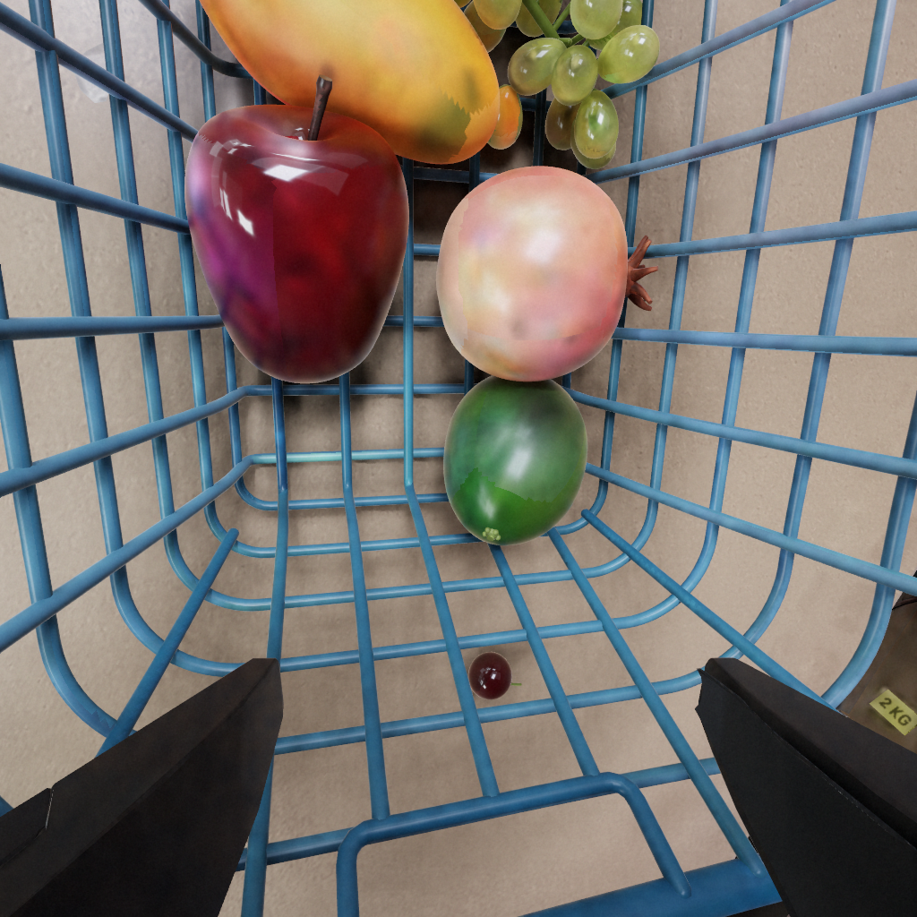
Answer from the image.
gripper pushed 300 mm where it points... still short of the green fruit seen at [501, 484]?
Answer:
No
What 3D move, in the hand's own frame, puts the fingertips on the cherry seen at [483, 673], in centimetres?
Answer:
Right by 0.7 cm, down by 11.2 cm, forward by 16.9 cm
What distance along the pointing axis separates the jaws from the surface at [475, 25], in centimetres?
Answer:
15.9 cm
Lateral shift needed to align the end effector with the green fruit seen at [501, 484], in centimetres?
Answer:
Right by 1.0 cm
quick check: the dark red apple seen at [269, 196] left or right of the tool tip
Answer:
Left
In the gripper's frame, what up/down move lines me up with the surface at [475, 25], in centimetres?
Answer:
Up by 16.6 cm
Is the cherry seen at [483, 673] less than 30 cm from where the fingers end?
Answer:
Yes
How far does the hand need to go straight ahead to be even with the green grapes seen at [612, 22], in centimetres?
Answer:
12.9 cm
